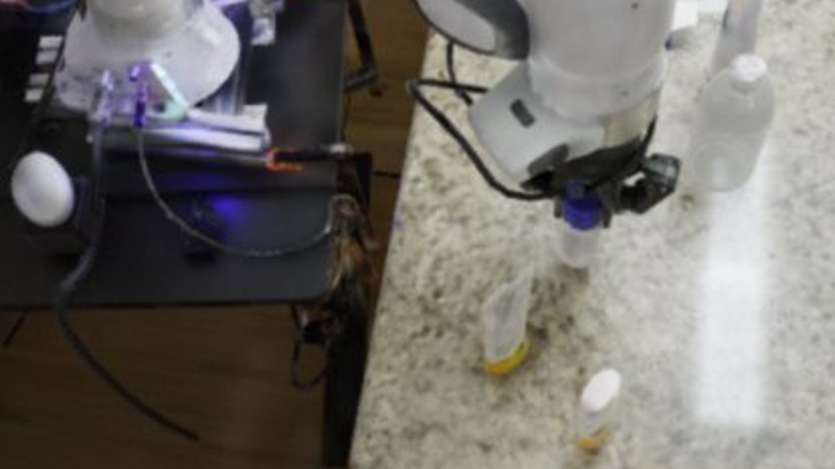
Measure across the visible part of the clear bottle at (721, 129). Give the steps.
True size ~ 6.2 cm
Endpoints: (693, 122), (763, 141)
Size in the image = sqrt((763 - 693)**2 + (141 - 122)**2) = 73 px
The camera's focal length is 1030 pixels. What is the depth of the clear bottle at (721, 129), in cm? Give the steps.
Depth = focal length * true size / size in the image = 1030 * 6.2 / 73 = 87.5 cm
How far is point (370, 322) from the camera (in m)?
1.91
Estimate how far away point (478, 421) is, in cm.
92.8
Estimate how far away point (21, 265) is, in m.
1.22
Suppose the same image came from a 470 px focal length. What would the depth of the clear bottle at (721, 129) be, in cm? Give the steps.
Depth = focal length * true size / size in the image = 470 * 6.2 / 73 = 39.9 cm
